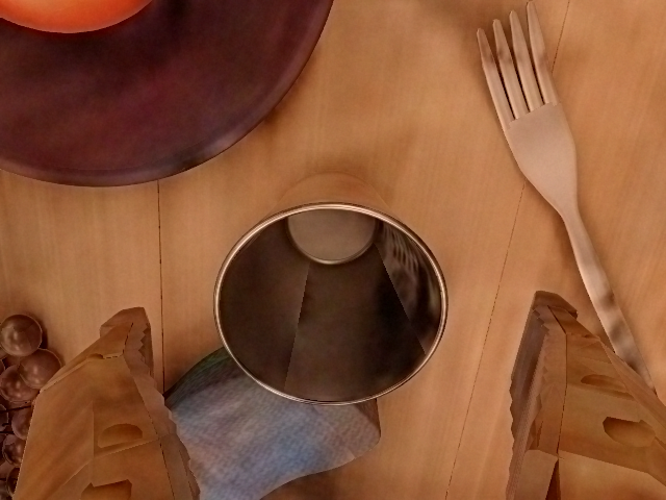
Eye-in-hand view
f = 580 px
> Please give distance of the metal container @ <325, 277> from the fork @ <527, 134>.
roughly 0.10 metres
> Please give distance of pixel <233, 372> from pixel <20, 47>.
roughly 0.15 metres
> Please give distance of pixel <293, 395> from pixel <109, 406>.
roughly 0.09 metres
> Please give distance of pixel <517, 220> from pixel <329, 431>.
roughly 0.12 metres
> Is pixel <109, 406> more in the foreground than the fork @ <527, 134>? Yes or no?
yes
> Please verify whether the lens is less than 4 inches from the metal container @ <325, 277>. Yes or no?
no
